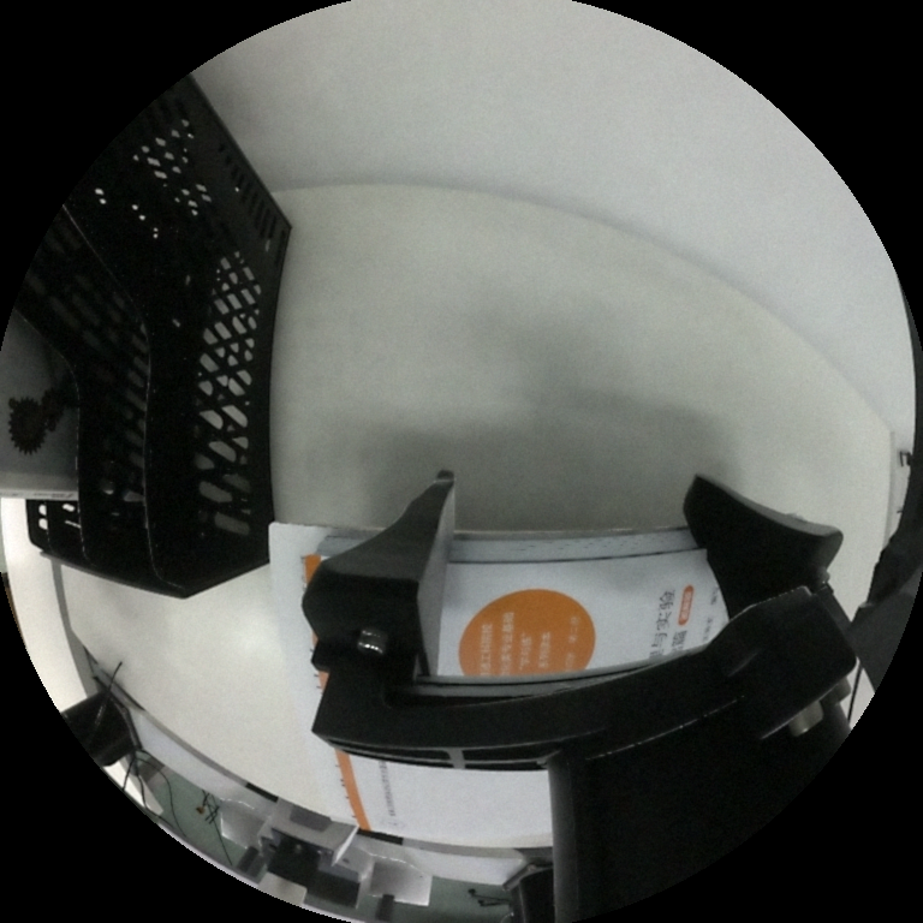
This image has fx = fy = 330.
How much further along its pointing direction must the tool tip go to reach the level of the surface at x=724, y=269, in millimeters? 137mm
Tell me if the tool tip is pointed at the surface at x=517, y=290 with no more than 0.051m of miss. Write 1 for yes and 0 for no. 0
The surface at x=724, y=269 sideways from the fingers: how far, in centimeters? right 16.5cm
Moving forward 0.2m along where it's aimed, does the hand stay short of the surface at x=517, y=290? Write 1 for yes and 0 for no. 0
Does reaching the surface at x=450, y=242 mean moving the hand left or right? left
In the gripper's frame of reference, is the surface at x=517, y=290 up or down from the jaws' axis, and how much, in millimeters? up 75mm
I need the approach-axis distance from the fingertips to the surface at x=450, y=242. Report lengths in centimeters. 13.8cm
